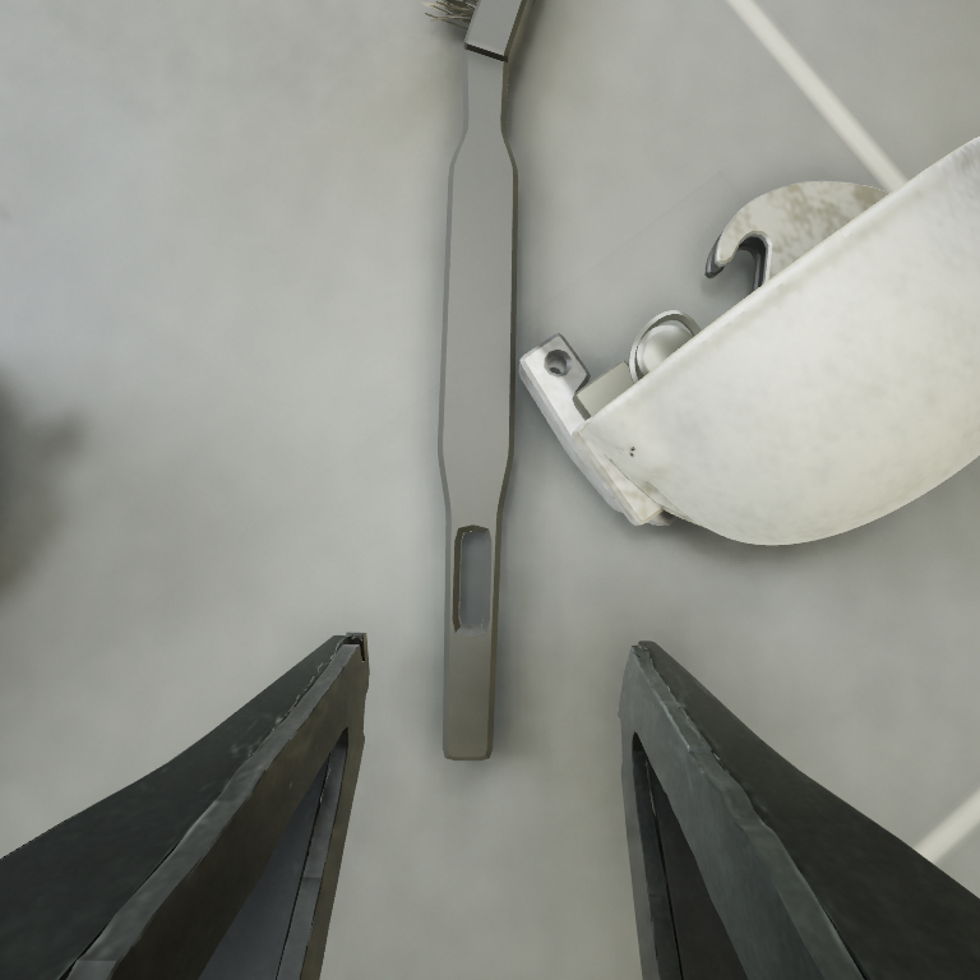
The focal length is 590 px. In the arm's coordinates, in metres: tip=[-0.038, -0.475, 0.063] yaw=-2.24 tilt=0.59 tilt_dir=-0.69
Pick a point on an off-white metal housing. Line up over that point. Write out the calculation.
Off-white metal housing: at (836, 397)
Spot straight below the gripper: (494, 642)
Error right in the image ≈ 0.048 m
Error up in the image ≈ 0.043 m
Image right, in the arm's axes = (cos(yaw), sin(yaw)) = (cos(-2.24), sin(-2.24)) = (-0.620, -0.784)
Image up, in the arm's axes = (-sin(yaw), cos(yaw)) = (0.784, -0.620)
Move = error right × image right + error up × image up = 0.048 × (-0.620, -0.784) + 0.043 × (0.784, -0.620) = (0.004, -0.064) m
New position = tip + move = (-0.038, -0.475) + (0.004, -0.064) = (-0.034, -0.539) m
Length of the move = √(0.004² + (-0.064)²) = 0.064 m
Lined up to begin with (within 0.02 m)? 0.064 ≥ 0.02, so no
